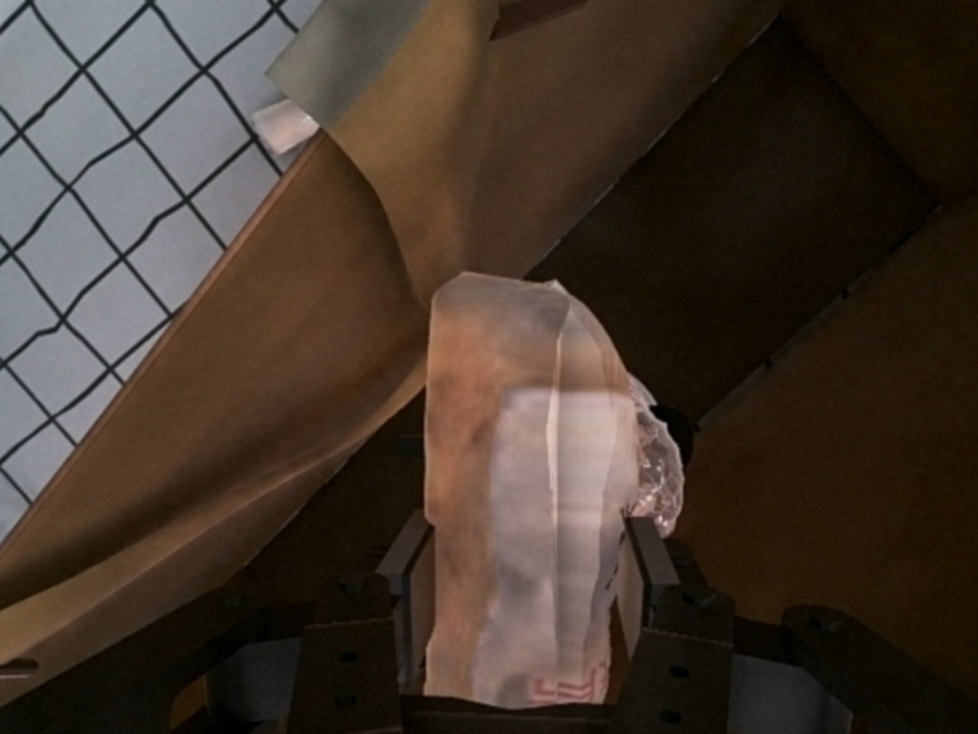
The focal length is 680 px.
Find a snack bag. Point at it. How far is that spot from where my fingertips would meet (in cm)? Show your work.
Where the fingertips would meet: at (531, 561), depth ≈ 15.4 cm
Snack bag: at (510, 600), depth ≈ 13.1 cm
Ahead = object depth - fingertip depth = 13.1 - 15.4 = -2.3 cm
Right of the fingertips ≈ -0.5 cm
Down from the fingertips ≈ 0.3 cm
Distance = √(ahead² + right² + down²) = √((-2.3)² + (-0.5)² + 0.3²) = 2.4 cm
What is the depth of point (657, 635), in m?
0.091
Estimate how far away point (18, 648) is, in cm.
12.7
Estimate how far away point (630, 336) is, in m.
0.351
